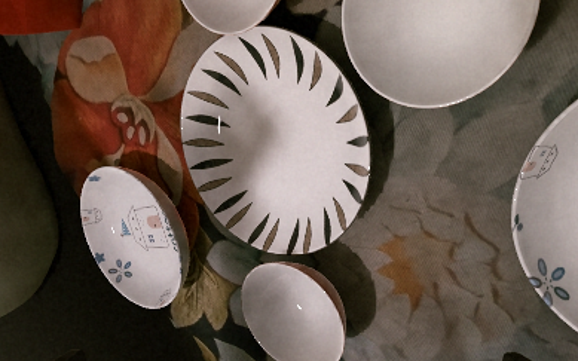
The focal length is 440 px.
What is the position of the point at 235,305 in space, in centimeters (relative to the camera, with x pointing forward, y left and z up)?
(50.2, 6.2, -14.5)

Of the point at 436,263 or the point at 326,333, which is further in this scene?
the point at 326,333

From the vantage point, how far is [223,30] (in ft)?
1.133

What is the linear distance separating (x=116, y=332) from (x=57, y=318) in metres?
0.194

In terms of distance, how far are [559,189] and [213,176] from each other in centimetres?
29.3

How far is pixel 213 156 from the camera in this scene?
436 millimetres

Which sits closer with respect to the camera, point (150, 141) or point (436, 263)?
point (436, 263)

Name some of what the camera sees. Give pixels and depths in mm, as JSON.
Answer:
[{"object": "white bowl", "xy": [275, 318], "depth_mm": 435}, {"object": "white leaf pattern plate", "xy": [280, 86], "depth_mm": 378}]

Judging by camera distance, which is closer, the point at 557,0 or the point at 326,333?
the point at 557,0

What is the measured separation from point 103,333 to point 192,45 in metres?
0.521

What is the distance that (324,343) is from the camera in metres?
0.409

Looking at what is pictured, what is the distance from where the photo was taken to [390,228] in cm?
36.5

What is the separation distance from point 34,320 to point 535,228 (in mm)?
917

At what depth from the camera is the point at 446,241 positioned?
34.2 centimetres

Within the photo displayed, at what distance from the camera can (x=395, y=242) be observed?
14.41 inches

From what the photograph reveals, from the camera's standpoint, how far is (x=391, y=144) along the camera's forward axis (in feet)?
1.132

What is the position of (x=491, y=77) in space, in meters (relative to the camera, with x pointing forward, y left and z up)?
(0.253, -0.114, 0.058)

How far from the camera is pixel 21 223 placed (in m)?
0.625
